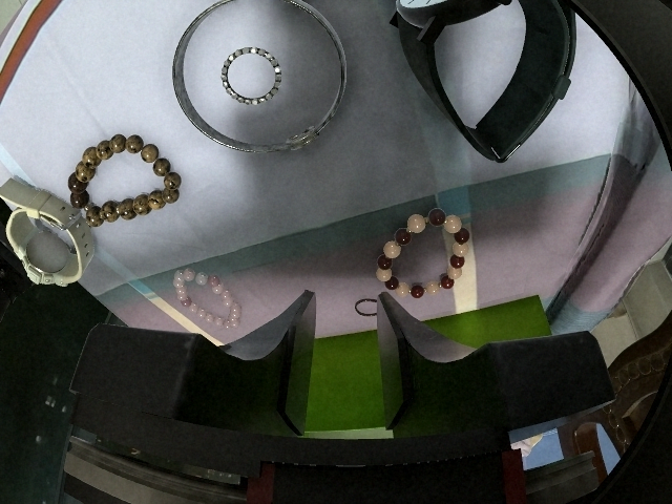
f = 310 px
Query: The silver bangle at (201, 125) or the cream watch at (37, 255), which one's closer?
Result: The silver bangle sits closer.
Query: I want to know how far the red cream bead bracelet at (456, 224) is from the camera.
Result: 13.1 cm.
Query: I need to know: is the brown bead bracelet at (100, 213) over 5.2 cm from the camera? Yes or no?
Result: yes
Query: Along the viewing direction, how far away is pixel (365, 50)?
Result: I'd estimate 8.3 cm.
